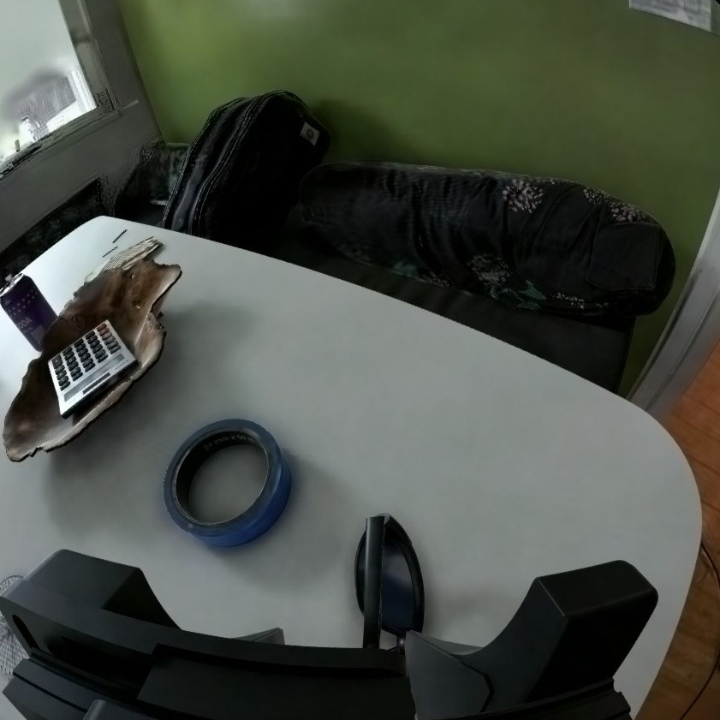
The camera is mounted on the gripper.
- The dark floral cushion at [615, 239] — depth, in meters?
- Approx. 0.486 m.
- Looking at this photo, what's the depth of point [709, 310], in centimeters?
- Approx. 51.6 cm.
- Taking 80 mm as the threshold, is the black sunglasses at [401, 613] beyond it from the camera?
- Yes.
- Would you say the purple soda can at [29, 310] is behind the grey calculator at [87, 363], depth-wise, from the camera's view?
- Yes.
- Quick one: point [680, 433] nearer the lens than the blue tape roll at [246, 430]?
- No.
